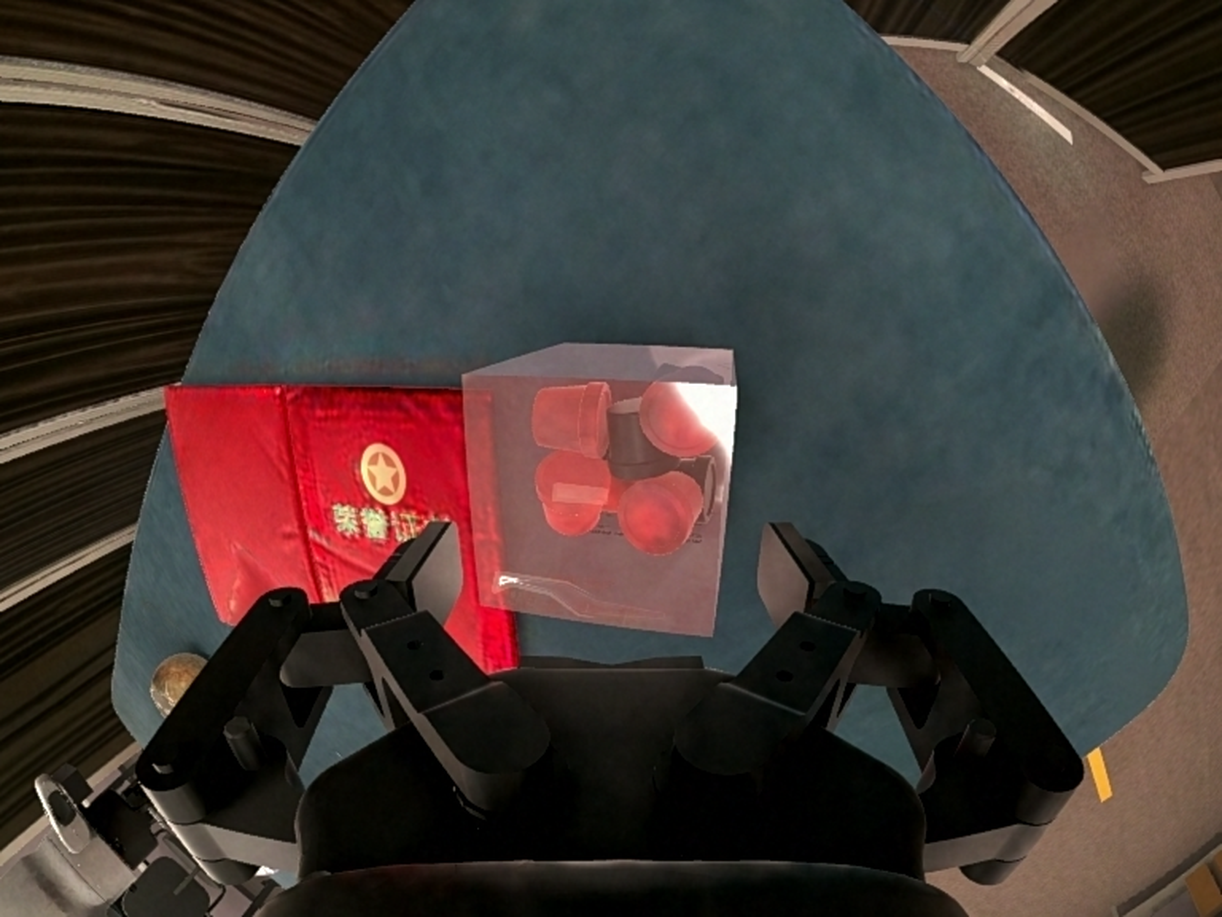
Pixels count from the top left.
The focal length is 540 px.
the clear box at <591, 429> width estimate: 8.2 cm
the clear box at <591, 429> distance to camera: 15.6 cm
